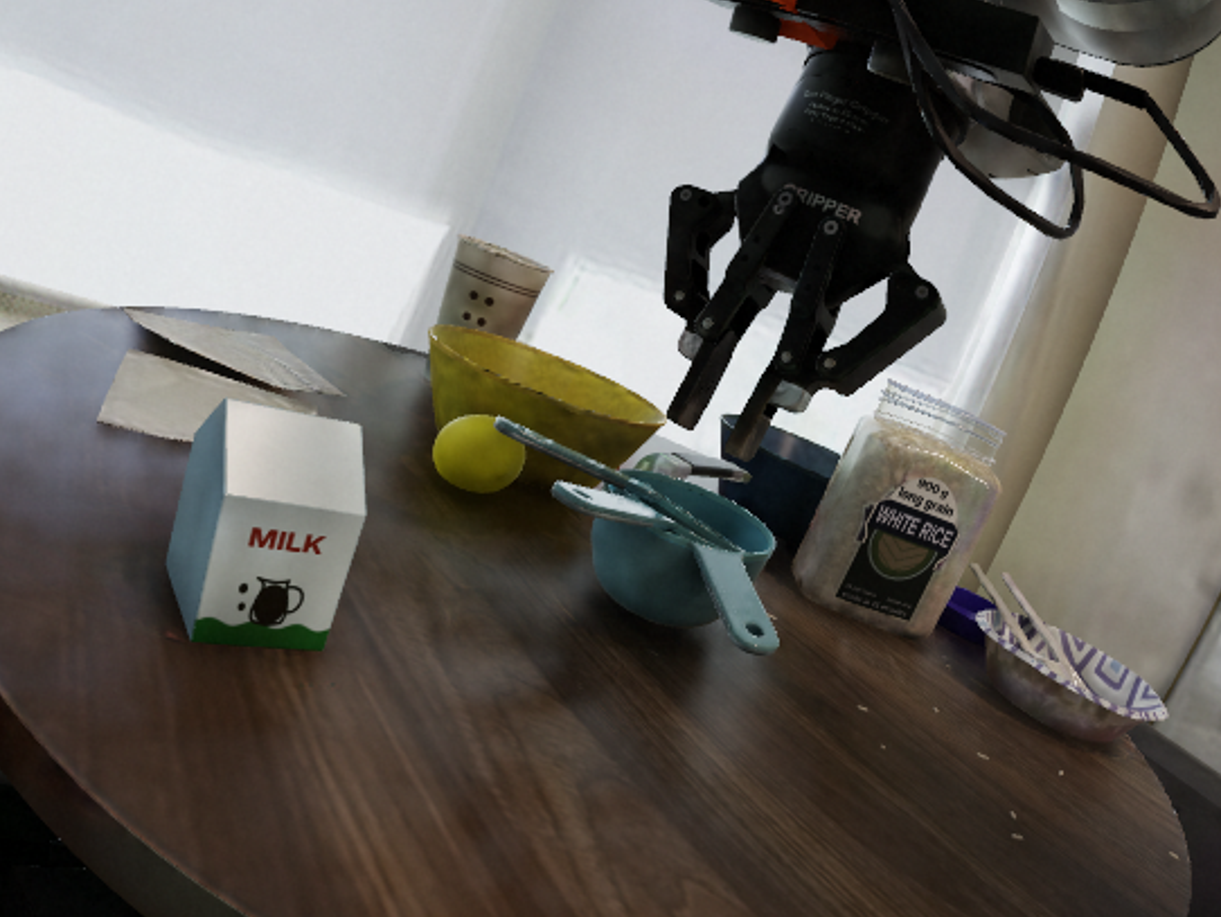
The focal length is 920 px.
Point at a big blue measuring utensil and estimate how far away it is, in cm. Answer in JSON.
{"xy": [629, 562], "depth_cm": 42.6}
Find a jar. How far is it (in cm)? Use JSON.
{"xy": [929, 447], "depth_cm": 56.1}
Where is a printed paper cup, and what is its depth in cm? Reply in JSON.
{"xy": [503, 287], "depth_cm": 73.1}
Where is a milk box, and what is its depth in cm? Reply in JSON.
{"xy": [237, 564], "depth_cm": 27.2}
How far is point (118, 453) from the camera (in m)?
0.376
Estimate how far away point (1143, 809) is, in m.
0.422
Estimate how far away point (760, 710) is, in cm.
39.6
